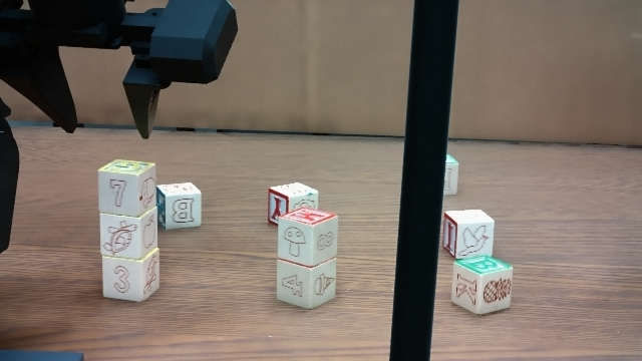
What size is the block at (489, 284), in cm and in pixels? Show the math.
Real span ≈ 4.0 cm
Endpoints: (452, 282), (511, 286)
Apparent span = √((511 - 452)² + (286 - 282)²) = 59 px
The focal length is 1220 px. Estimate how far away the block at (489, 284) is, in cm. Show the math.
Depth = focal length × real span / apparent span = 1220 × 4.0 / 59 = 82.7 cm
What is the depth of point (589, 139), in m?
1.286
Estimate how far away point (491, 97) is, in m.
1.278
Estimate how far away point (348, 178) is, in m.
1.143
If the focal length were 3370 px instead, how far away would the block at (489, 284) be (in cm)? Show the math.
Depth = focal length × real span / apparent span = 3370 × 4.0 / 59 = 228.5 cm
